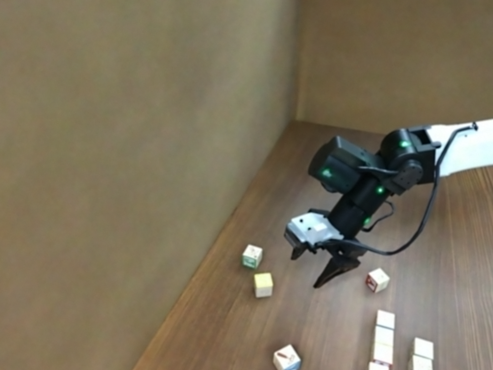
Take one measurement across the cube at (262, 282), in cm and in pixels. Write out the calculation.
Real size ≈ 4.2 cm
Edges: (262, 273), (264, 296)
Apparent size = √((264 - 262)² + (296 - 273)²) = 23 px
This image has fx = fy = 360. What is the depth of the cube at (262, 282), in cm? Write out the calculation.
Distance from the camera = focal length · real size / apparent size = 360 · 4.2 / 23 = 65.7 cm
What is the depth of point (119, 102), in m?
0.388
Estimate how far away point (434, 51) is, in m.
1.063
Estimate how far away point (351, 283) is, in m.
0.723
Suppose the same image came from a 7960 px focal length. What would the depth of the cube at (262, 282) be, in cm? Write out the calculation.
Distance from the camera = focal length · real size / apparent size = 7960 · 4.2 / 23 = 1453.6 cm
